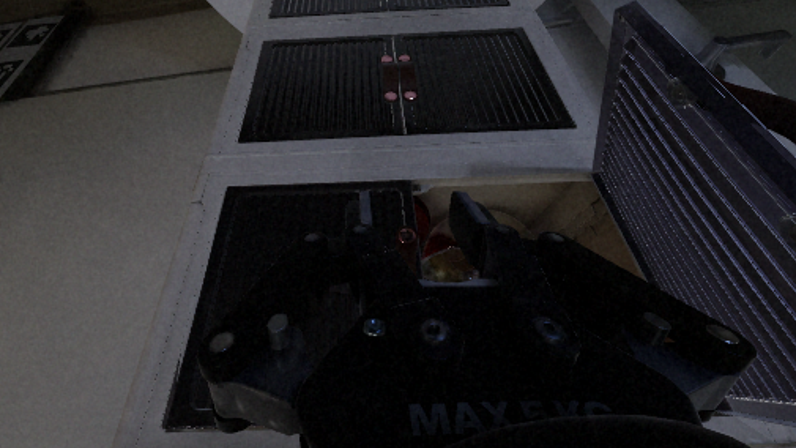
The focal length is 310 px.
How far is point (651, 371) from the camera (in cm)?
6.9
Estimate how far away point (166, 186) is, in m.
0.81
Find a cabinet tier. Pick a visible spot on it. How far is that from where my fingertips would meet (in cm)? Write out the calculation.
Where the fingertips would meet: pixel (411, 208), depth ≈ 16.8 cm
Cabinet tier: pixel (498, 85), depth ≈ 40.1 cm
Ahead = object depth - fingertip depth = 40.1 - 16.8 = 23.3 cm
Right of the fingertips ≈ 15.2 cm
Down from the fingertips ≈ -14.8 cm
Total distance = sqrt(ahead^2 + right^2 + down^2) = sqrt(23.3^2 + 15.2^2 + (-14.8)^2) = 31.5 cm
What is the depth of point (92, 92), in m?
1.08
